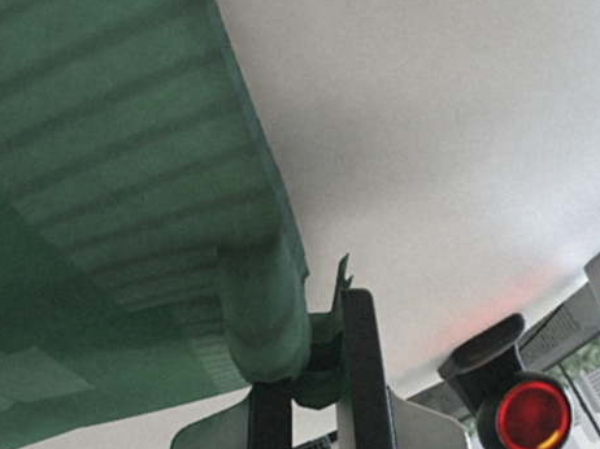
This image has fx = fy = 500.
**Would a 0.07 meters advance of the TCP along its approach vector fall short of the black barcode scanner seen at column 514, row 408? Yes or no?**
Yes.

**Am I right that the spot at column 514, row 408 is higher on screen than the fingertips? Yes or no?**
No.

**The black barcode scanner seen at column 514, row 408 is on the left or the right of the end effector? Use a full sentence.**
To grasp the black barcode scanner seen at column 514, row 408, the jaws have to slide right.

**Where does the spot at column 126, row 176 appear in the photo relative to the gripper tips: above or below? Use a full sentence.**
The spot at column 126, row 176 appears above the gripper tips in the photo.

